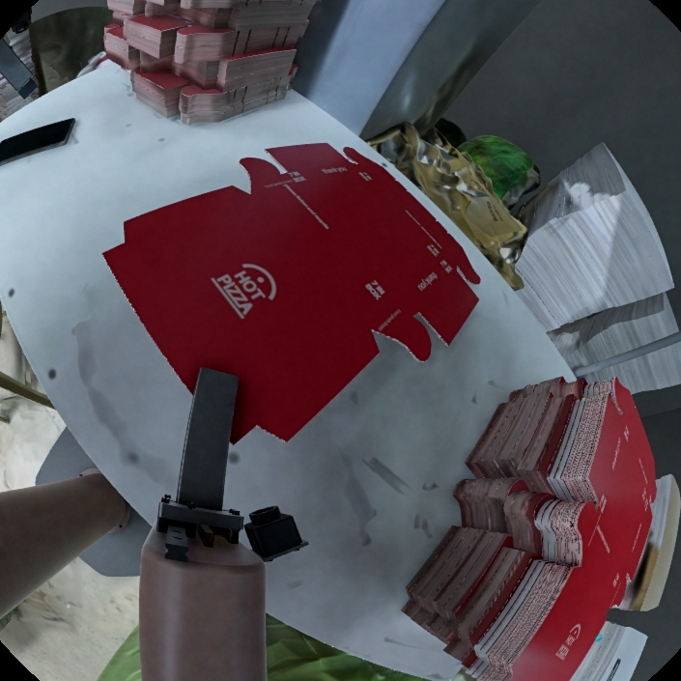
[request] Give me the range from the camera to the surface at [293, 273]. Measure in centimetres. Round it.
[reply] 23
[request] Quick one: depth of the surface at [387, 238] (centimetres)? Round it.
[reply] 31
[request] What's the distance to the surface at [234, 655] from the camera position (centimetres)? Round it.
[reply] 6
[request] Using depth, how far is the surface at [442, 277] from the surface at [146, 220] (centimetres)? Round it.
[reply] 29
